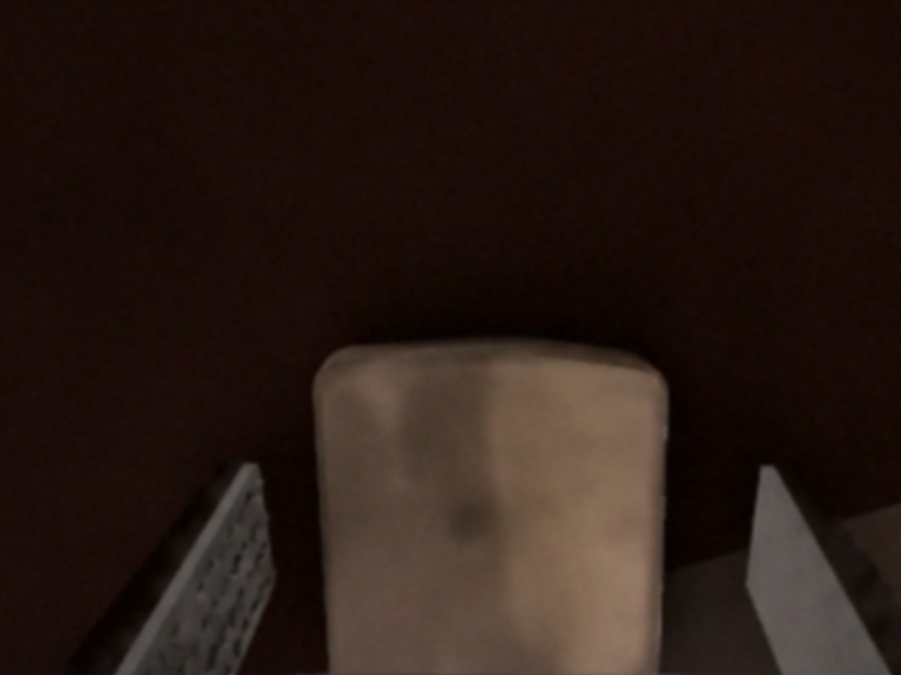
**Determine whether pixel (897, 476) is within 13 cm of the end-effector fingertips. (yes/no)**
Yes.

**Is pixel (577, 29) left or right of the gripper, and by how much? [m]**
Right 0.012 m.

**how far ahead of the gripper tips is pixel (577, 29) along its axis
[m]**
0.033 m.

